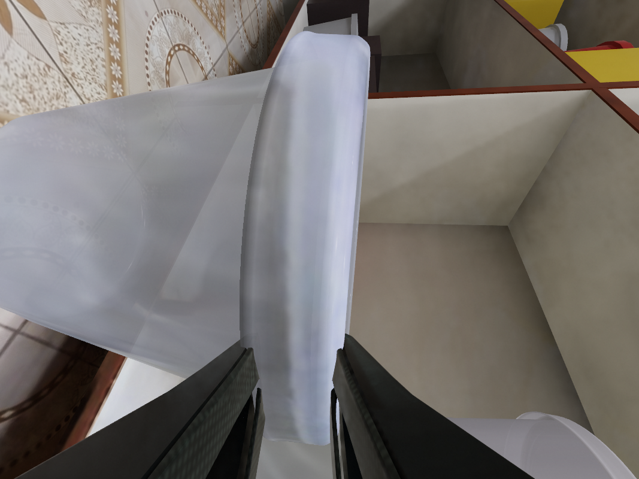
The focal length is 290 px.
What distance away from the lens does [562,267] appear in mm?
569

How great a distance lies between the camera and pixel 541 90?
52.0cm

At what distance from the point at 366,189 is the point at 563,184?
0.38 metres

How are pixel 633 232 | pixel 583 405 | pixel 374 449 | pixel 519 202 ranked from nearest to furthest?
pixel 374 449
pixel 633 232
pixel 583 405
pixel 519 202

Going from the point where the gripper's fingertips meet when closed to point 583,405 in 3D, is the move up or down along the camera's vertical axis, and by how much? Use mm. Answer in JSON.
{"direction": "down", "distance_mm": 245}

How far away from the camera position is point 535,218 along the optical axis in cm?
65.6

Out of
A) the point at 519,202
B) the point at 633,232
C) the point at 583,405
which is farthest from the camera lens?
the point at 519,202

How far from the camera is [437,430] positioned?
0.04 m

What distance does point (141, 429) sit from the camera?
1.42 inches

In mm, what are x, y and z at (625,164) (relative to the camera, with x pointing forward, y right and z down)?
(447, 444, -108)

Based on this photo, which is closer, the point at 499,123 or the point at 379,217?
the point at 499,123

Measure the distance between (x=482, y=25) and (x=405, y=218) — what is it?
0.72 m

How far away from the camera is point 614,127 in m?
0.47

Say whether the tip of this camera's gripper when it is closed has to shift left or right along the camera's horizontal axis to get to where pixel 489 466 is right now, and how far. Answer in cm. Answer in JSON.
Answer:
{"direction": "right", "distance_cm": 2.5}

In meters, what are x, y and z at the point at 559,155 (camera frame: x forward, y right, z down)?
(0.589, 0.462, -0.161)

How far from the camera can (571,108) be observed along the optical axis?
53.9 centimetres

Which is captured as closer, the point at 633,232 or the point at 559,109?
the point at 633,232

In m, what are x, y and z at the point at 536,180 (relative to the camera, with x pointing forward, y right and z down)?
(0.658, 0.468, -0.128)

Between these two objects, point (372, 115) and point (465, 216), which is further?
point (465, 216)

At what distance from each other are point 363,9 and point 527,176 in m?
0.92

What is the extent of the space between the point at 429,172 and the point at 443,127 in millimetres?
106

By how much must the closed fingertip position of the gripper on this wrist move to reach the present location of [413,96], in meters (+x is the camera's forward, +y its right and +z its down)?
(0.463, 0.177, -0.292)

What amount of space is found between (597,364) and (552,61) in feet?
1.89

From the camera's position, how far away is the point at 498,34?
854 millimetres

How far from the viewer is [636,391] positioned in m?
0.42

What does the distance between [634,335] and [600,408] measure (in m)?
0.14

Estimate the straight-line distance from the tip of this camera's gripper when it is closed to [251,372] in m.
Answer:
0.02
